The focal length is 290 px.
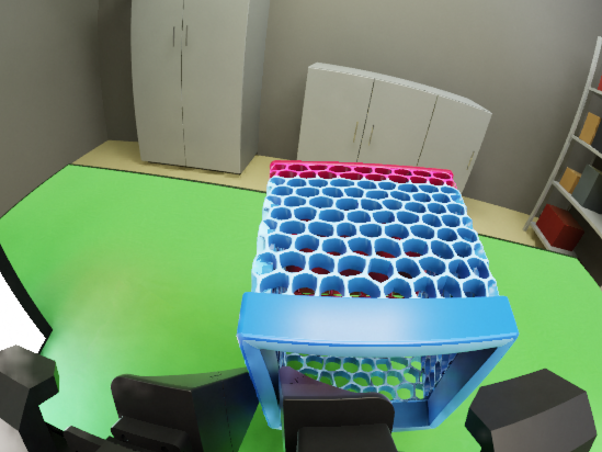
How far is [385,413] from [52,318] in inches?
15.27

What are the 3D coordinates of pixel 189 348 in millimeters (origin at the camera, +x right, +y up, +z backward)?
(-117, -127, -267)

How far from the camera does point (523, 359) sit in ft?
0.898

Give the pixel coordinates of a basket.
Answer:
(456,300)

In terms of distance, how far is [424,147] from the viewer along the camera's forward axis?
5.565ft

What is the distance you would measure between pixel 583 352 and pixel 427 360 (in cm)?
40.8

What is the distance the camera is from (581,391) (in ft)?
0.127

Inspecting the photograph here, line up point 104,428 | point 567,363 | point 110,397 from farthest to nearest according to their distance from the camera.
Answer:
point 567,363, point 110,397, point 104,428

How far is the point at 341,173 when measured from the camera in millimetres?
184

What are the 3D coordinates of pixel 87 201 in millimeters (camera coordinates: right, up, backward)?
(-409, 48, -445)

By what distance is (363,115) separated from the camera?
1.656 m

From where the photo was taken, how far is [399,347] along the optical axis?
0.252 ft

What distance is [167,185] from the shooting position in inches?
20.07

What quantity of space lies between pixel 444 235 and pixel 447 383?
0.239 ft

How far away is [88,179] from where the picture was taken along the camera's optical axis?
1.664 ft

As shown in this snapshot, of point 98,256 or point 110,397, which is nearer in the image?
point 110,397

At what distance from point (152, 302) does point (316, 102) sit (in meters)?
1.617

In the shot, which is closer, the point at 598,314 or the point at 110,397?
the point at 110,397
